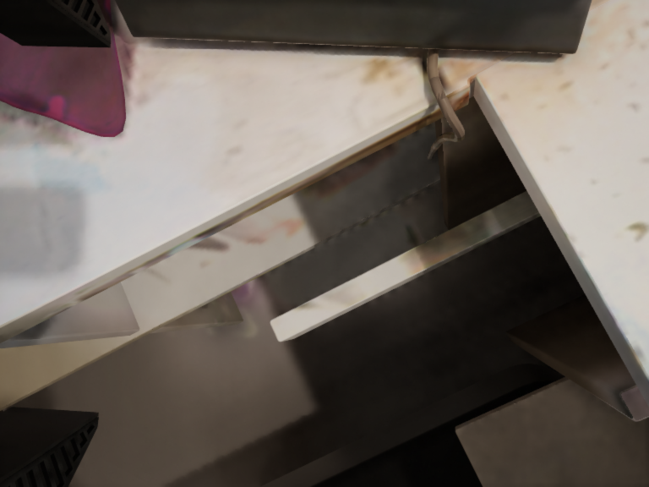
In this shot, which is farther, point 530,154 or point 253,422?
point 253,422

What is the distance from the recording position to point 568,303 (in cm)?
98.0

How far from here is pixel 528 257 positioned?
1.018 m

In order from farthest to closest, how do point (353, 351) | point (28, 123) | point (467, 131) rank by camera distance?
point (353, 351)
point (467, 131)
point (28, 123)

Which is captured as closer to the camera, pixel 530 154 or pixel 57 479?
pixel 57 479

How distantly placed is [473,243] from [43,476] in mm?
370

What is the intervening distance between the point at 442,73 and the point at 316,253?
780 mm

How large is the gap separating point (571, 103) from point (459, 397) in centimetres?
63.4

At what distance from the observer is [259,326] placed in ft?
3.632

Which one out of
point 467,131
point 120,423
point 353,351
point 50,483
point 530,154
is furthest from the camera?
point 120,423

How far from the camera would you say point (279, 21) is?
322 mm

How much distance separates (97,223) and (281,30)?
0.162m

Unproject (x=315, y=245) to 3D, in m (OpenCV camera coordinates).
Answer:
(-0.011, 0.003, 0.715)

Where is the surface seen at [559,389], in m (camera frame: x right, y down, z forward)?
(0.232, 0.143, 0.583)

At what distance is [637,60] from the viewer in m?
0.309

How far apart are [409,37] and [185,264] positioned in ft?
1.635

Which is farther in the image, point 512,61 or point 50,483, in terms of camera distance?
point 512,61

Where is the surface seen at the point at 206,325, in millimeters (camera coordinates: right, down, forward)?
(-190, 131, 953)

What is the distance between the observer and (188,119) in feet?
1.182

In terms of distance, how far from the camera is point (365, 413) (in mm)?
1051

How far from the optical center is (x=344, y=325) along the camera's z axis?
107.4 centimetres

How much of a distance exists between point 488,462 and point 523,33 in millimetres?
441

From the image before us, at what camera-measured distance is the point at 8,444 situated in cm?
15.0
